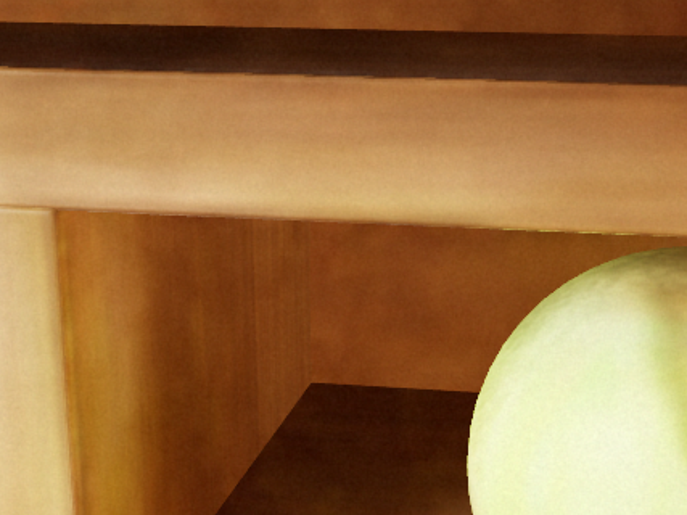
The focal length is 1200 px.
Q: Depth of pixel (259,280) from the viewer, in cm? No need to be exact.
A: 26 centimetres from the camera.
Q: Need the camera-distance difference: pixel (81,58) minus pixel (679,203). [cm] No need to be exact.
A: Roughly 3 centimetres farther from the camera.
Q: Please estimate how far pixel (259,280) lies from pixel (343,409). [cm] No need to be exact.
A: I get 5 centimetres.
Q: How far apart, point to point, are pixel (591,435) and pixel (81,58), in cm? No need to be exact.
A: Approximately 9 centimetres.
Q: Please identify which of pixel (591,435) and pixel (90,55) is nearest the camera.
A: Pixel (591,435) is nearer.
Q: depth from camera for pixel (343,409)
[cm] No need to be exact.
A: Somewhere near 29 centimetres.
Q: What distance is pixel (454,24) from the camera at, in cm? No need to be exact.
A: It's roughly 28 centimetres from the lens.
